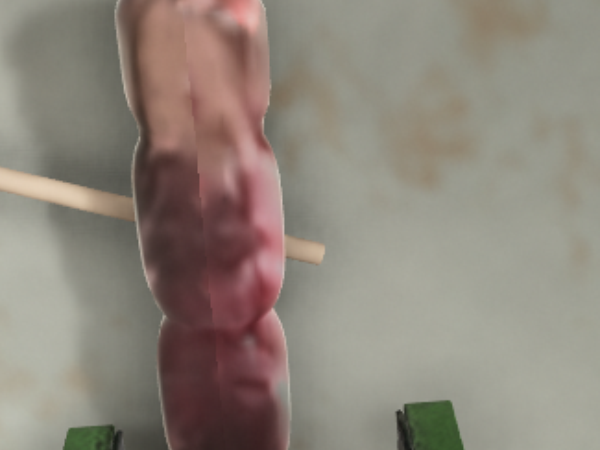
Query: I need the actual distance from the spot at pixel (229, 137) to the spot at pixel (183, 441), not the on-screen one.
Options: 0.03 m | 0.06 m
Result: 0.06 m
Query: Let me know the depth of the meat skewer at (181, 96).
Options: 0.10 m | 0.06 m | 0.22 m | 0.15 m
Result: 0.15 m
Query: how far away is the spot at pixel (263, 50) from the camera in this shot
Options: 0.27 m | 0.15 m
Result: 0.15 m
